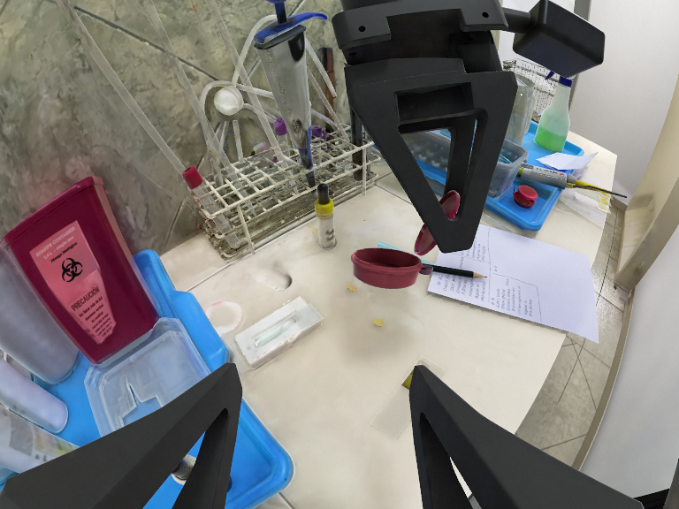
Query: Quick one: depth of the long glass pipette at 261,117, in inches? Digits only.
Result: 12.2
Query: Quick one: depth of point 267,321, in inches? Digits only.
Result: 10.7
Query: Quick one: depth of the cream test tube rack at 208,221, in inches? Digits only.
Result: 13.0
Query: Quick one: depth of the dark red round container at 367,271, in inches? Digits only.
Result: 5.9
Query: Quick one: depth of the white tubing at 228,97, in inches? Digits only.
Result: 11.4
Query: Quick one: depth of point 235,86, in inches? Digits only.
Result: 11.7
